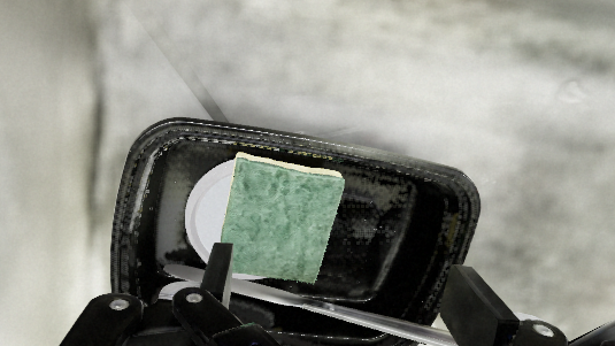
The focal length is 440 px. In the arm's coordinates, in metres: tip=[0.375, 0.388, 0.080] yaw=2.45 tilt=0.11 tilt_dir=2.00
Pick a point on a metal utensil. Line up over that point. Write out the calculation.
Metal utensil: pixel (401, 329)
Going straight down, the gripper lands at: (298, 182)
Error right in the picture ≈ 0.080 m
Error up in the picture ≈ -0.093 m
Picture right, in the arm's axes = (cos(yaw), sin(yaw)) = (cos(2.45), sin(2.45)) = (-0.770, 0.638)
Picture up, in the arm's axes = (-sin(yaw), cos(yaw)) = (-0.638, -0.770)
Move = error right · picture right + error up · picture up = 0.080 · (-0.770, 0.638) + (-0.093) · (-0.638, -0.770) = (-0.002, 0.123) m
Target = tip + move = (0.375, 0.388) + (-0.002, 0.123) = (0.373, 0.511) m
Length of the move = √((-0.002)² + 0.123²) = 0.123 m
Lined up already (within 0.02 m)? 0.123 ≥ 0.02, so no
